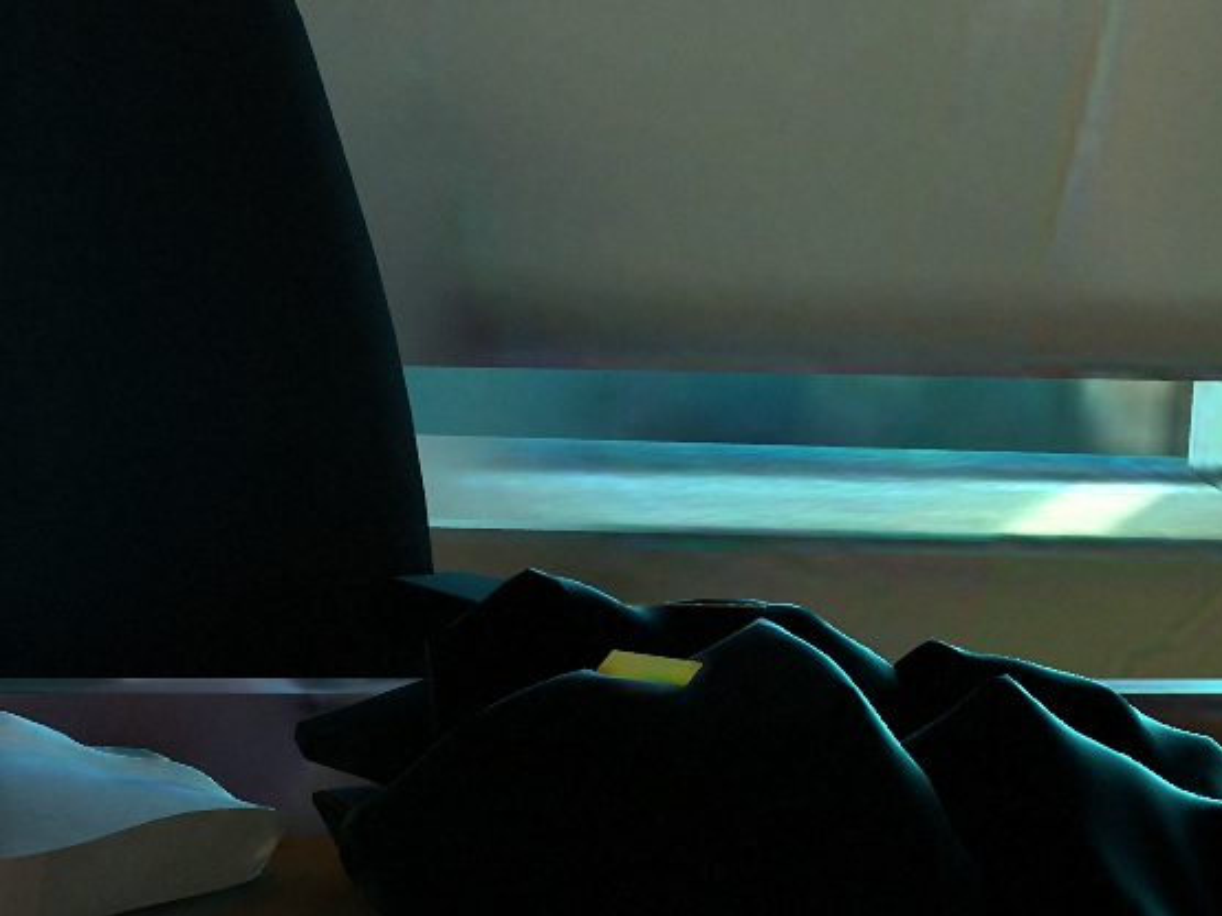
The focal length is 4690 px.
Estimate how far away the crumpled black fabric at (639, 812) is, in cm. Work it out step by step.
True size ≈ 22.6 cm
Edge pixels: (381, 788), (959, 842)
Size in pixels = √((959 − 381)² + (842 − 788)²) = 581 px
Depth = focal length × true size ÷ size in pixels = 4690 × 22.6 ÷ 581 = 182.4 cm
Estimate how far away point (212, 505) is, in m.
2.531
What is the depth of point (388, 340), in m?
2.589
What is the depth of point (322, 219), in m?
2.581
